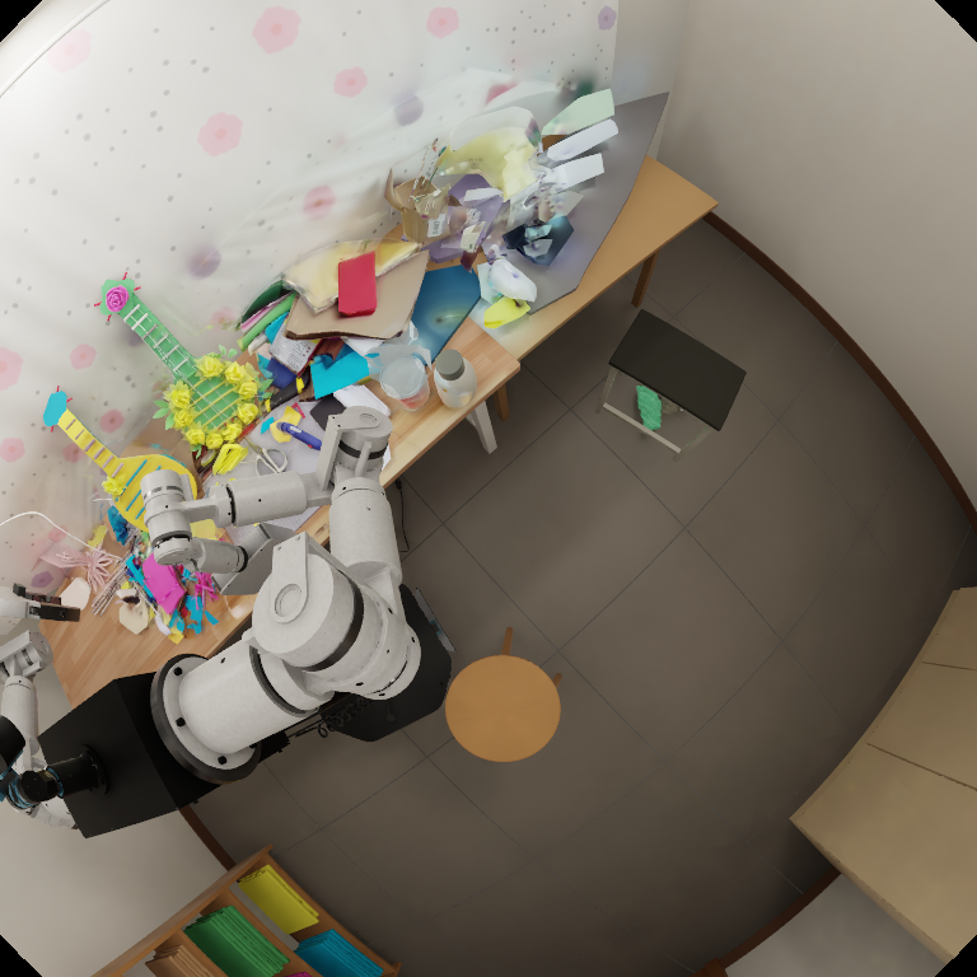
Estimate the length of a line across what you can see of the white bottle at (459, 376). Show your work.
Physical span ≈ 8.5 cm
Endpoints: (435, 384), (474, 372)
Span in pixels = √((474 − 435)² + (384 − 372)²) = 41 px
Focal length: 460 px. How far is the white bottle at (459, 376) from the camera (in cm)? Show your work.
Depth = focal length × physical span / span in pixels = 460 × 8.5 / 41 = 95.4 cm
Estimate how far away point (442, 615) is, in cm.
165.5
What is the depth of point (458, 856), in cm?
144.5
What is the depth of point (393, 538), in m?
0.607
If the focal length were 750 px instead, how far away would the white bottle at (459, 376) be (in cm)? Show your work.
Depth = focal length × physical span / span in pixels = 750 × 8.5 / 41 = 155.5 cm
